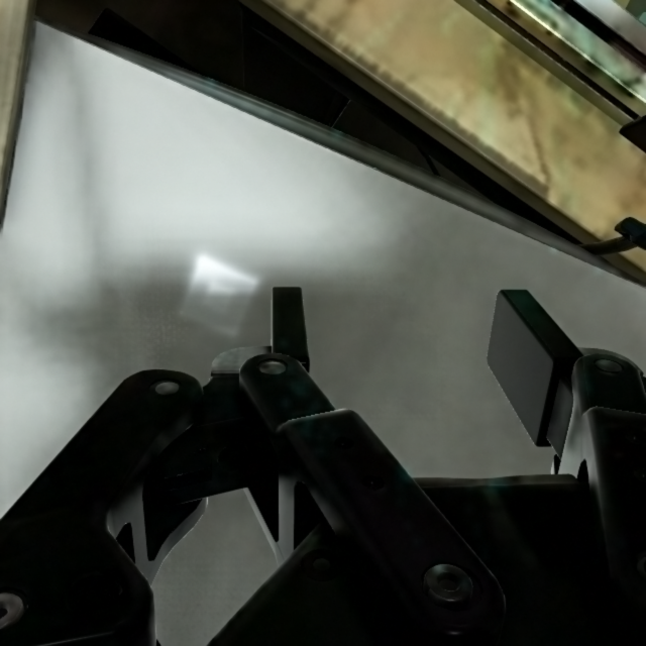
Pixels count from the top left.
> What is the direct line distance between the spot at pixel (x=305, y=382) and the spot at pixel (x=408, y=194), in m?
Approximately 0.125 m.
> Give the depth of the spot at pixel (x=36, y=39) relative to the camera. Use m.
Approximately 0.212 m.
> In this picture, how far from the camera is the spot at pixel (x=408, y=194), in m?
Approximately 0.226 m.
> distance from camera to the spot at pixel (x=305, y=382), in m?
Approximately 0.117 m.
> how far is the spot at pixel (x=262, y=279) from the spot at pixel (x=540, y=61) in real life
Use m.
Approximately 0.295 m.
